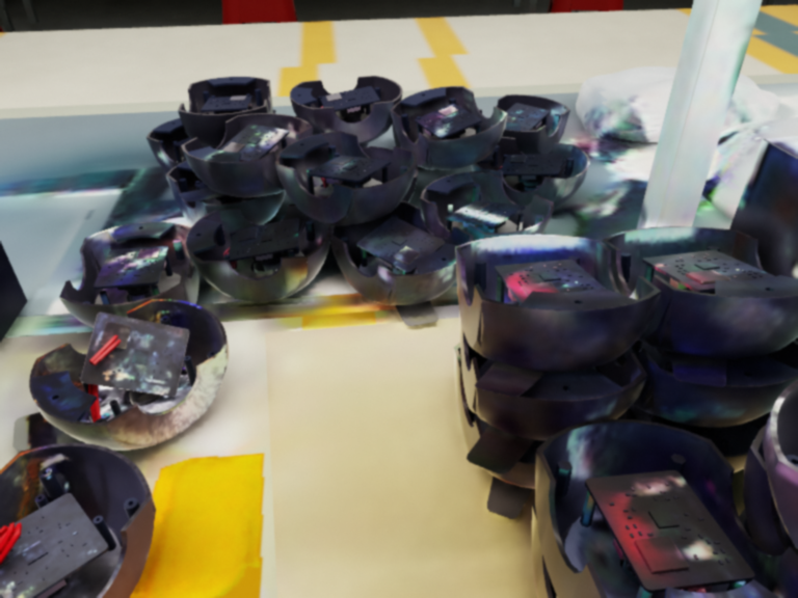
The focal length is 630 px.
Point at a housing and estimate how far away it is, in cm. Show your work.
Position in the image: (242, 247)
Opposite edges: (190, 257), (328, 251)
Span in pixels = sqrt((328 - 190)^2 + (257 - 251)^2) = 138 px
True span: about 9.4 cm
Depth = focal length * true span / span in pixels = 630 * 9.4 / 138 = 42.9 cm
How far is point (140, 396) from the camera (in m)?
0.382
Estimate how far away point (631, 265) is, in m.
0.346
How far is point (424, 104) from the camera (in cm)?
58.7
